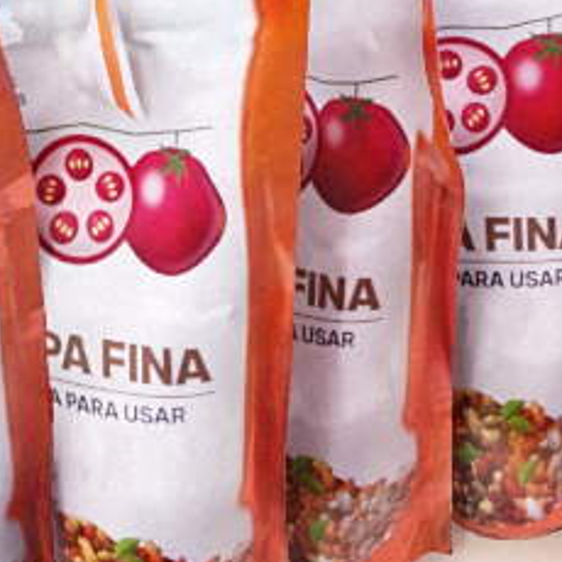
How far would I have to move to get from the point at x=389, y=47 to the point at x=15, y=228 in a straight line? I need it in inches.

3.8in

Guess how far the point at x=81, y=267 is from the lens. I need it in inches.

12.9in

If I'm looking through this camera, how far away is the point at x=282, y=50? I need it in inches.

11.8in

Tell me the distance between the camera and the point at x=45, y=98. I need it in inches.

12.8in

Tell me how far into the scene the point at x=8, y=492 sits, measured from the camera. I need it in inches.

13.5in

Please determine how far apart the point at x=282, y=50 and the point at x=272, y=463 are. I need it in inches.

4.1in

